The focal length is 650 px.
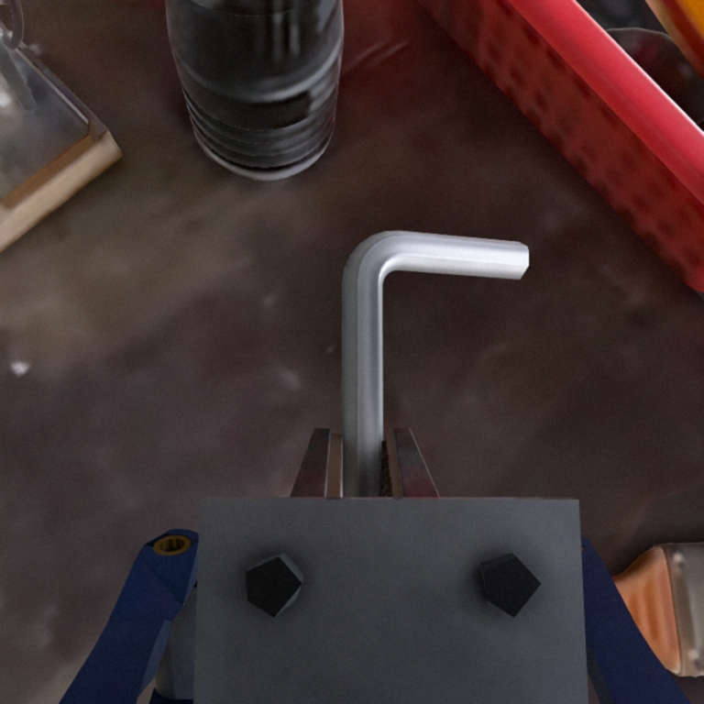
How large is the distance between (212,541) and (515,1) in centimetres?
19.0

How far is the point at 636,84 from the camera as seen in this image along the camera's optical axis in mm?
178

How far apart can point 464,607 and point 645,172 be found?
7.80 inches

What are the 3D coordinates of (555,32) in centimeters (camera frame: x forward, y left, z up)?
(18.2, -5.7, 9.0)

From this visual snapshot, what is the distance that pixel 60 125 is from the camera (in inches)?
8.66

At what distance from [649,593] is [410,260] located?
0.422 feet

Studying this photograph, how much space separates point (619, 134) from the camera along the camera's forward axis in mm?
205

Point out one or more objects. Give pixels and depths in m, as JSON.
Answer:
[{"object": "silver allen wrench", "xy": [473, 255], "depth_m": 0.177}]

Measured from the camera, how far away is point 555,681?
45 millimetres

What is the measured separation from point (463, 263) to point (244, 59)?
81 mm

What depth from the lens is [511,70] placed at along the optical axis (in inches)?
9.19

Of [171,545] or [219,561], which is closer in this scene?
[219,561]

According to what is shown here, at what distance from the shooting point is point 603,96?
0.600 feet

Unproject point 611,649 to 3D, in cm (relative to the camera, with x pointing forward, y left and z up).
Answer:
(8.5, -3.4, -3.9)

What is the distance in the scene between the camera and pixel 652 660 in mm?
83

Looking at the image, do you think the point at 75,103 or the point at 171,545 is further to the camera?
the point at 75,103

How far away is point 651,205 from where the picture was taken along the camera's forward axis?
0.715ft

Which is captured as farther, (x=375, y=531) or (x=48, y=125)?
(x=48, y=125)
